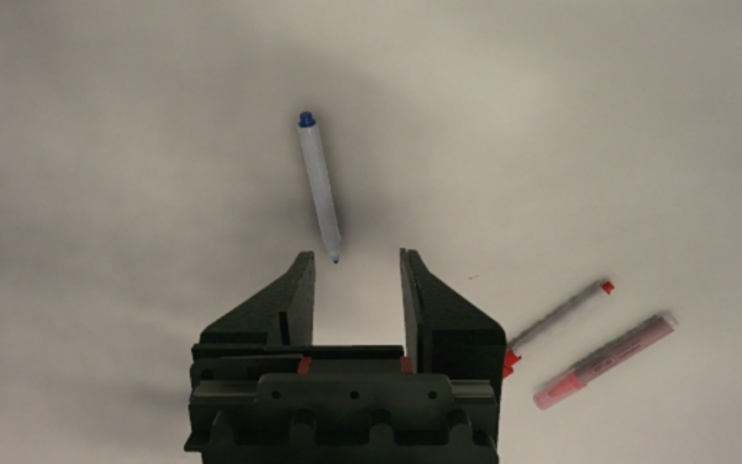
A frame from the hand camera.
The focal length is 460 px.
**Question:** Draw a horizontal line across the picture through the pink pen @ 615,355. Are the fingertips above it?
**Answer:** yes

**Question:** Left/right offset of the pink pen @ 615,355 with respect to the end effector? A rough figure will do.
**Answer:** 17 centimeters to the right

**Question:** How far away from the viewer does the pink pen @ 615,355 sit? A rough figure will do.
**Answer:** 31 centimeters

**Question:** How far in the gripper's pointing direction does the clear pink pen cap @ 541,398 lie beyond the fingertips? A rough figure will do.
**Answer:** 9 centimeters

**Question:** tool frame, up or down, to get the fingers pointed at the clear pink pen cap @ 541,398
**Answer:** down

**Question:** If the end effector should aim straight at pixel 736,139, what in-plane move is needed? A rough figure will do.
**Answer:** 18 centimeters to the right; 6 centimeters up

